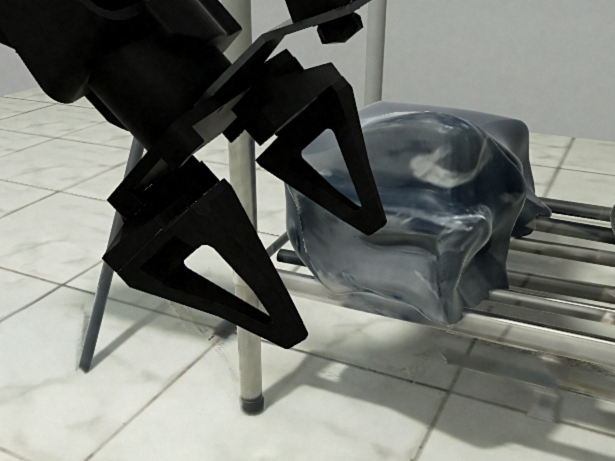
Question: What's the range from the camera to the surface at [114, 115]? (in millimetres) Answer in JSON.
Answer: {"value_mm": 320}

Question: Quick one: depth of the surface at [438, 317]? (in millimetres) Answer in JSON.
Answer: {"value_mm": 927}

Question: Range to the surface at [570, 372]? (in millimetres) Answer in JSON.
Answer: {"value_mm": 1294}

